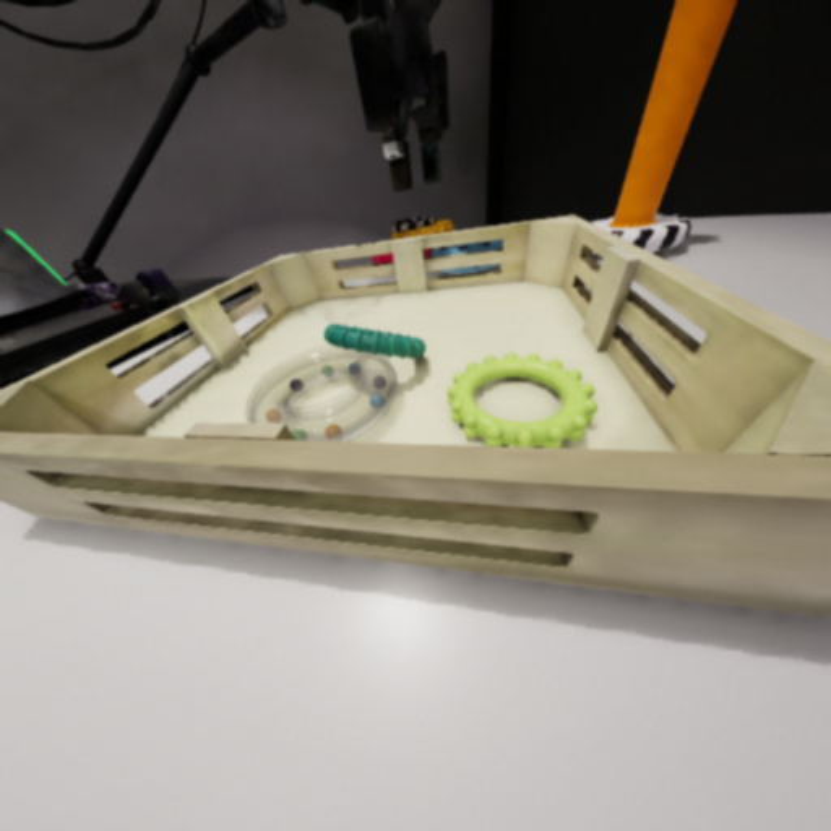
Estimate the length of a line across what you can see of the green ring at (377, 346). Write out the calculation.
True span ~ 6.0 cm
Edges: (324, 334), (425, 349)
Apparent span = sqrt((425 - 324)**2 + (349 - 334)**2) = 102 px
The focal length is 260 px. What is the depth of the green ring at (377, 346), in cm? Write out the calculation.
Depth = focal length * true span / apparent span = 260 * 6.0 / 102 = 15.3 cm
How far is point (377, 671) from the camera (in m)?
0.072
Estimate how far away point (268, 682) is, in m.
0.074
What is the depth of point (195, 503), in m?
0.083
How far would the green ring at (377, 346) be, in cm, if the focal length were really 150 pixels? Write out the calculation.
Depth = focal length * true span / apparent span = 150 * 6.0 / 102 = 8.8 cm
